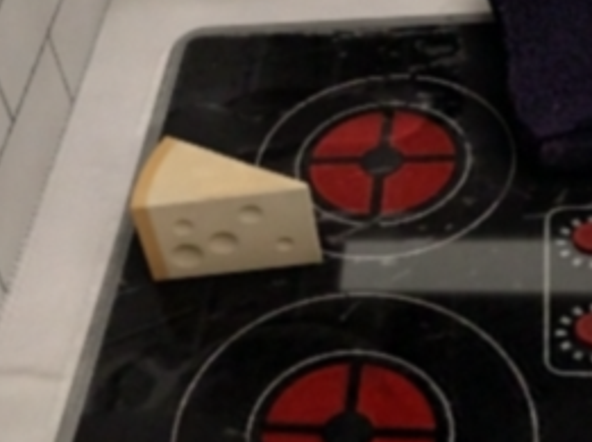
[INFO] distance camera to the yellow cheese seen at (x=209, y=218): 45 cm
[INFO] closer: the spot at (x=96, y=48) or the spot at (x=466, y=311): The spot at (x=466, y=311)
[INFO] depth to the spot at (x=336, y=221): 48 cm
